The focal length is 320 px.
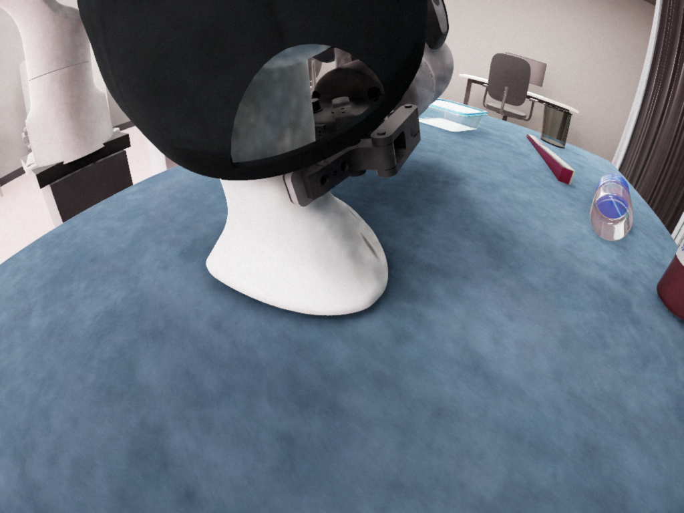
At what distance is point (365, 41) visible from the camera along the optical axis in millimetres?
94

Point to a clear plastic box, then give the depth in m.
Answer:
[427,117], 0.591 m

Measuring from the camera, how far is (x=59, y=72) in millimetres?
266

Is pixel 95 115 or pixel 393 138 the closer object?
pixel 393 138

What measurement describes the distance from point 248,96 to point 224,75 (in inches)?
1.91

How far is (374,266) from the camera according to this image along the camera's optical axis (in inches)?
7.65

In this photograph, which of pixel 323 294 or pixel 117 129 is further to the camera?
pixel 117 129

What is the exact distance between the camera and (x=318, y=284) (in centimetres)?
17.4

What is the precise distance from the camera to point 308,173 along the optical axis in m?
0.154

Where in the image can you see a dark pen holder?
(552, 114)

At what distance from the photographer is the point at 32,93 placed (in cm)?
26.1

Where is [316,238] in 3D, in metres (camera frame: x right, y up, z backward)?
(-0.014, 0.010, -0.181)

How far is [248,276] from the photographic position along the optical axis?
0.584 feet

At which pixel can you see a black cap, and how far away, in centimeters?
[181,80], 8.9 centimeters

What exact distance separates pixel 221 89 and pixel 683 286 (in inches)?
15.02

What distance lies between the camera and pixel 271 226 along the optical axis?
17.4 centimetres

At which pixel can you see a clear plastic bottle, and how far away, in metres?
[609,211], 0.267 metres

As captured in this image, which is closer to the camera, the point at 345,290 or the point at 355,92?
the point at 345,290

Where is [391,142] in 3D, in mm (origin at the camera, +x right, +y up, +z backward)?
(26, 60, -160)

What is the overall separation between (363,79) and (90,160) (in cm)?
43.1

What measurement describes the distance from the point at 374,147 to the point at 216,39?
10.1 cm
